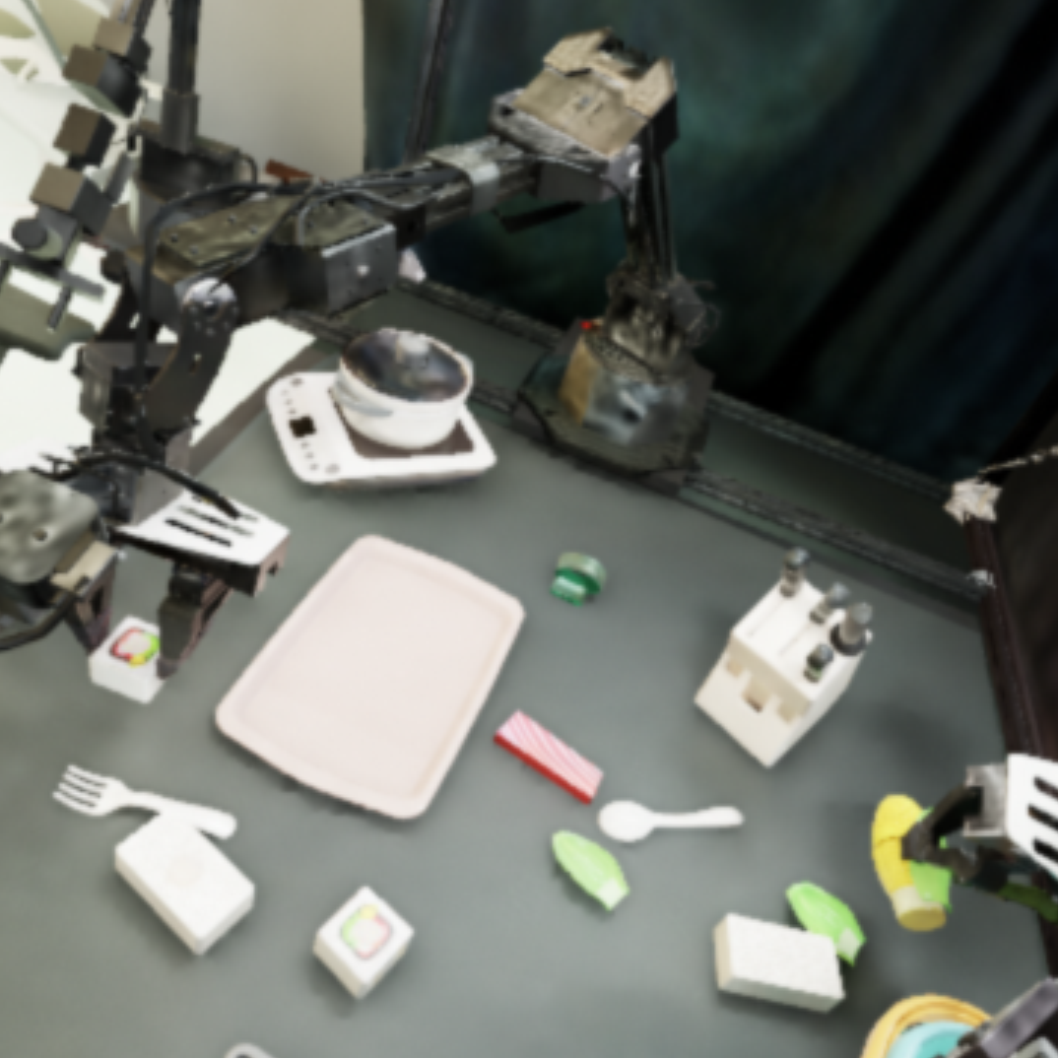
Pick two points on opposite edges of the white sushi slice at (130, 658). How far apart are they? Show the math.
Real span ≈ 4.1 cm
Edges: (118, 691), (145, 623)
Span in the image = √((145 − 118)² + (691 − 623)²) = 73 px
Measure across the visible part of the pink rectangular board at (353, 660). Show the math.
Real span ≈ 15.3 cm
Edges: (287, 623), (472, 726)
Span in the image = √((472 − 287)² + (726 − 623)²) = 212 px
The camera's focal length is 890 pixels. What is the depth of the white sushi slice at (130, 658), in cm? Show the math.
Distance = focal length × real span / span in the image = 890 × 4.1 / 73 = 50.0 cm
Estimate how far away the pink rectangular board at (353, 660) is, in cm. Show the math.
Distance = focal length × real span / span in the image = 890 × 15.3 / 212 = 64.2 cm
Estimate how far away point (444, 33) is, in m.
0.921
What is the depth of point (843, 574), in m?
0.884
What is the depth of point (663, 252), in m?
0.766
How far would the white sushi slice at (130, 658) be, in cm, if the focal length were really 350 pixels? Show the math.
Distance = focal length × real span / span in the image = 350 × 4.1 / 73 = 19.7 cm
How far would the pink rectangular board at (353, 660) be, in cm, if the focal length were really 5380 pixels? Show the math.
Distance = focal length × real span / span in the image = 5380 × 15.3 / 212 = 388.3 cm
